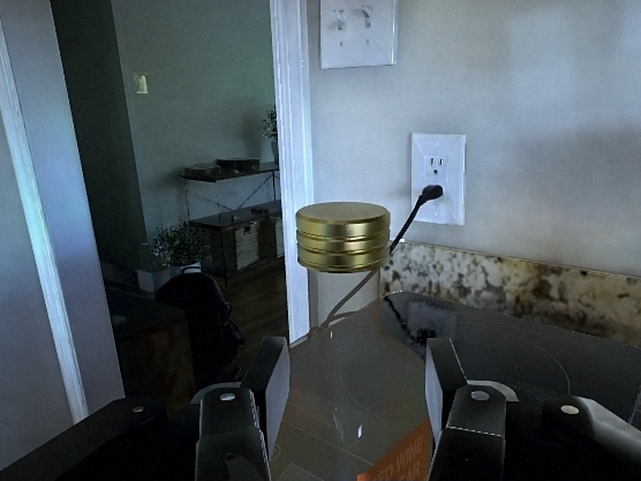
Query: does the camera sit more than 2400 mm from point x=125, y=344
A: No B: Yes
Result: A: No
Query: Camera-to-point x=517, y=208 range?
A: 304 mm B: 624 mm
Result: B: 624 mm
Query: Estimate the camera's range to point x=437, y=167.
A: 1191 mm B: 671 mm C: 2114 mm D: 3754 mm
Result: B: 671 mm
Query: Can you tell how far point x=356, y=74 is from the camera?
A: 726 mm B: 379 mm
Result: A: 726 mm
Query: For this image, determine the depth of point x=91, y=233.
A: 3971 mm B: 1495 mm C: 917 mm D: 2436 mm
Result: B: 1495 mm
